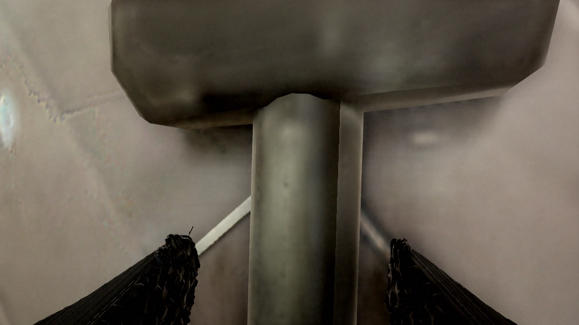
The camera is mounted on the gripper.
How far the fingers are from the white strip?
3.7 centimetres
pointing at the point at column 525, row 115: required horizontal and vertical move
right by 6.2 centimetres, up by 3.5 centimetres
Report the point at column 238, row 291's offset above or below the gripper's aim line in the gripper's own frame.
down by 2.5 centimetres
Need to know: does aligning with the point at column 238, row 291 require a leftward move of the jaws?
yes
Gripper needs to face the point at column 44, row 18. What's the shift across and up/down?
left by 10.4 centimetres, up by 5.1 centimetres
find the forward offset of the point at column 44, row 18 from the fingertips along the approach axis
8.1 centimetres
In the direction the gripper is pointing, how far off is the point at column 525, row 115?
1.7 centimetres
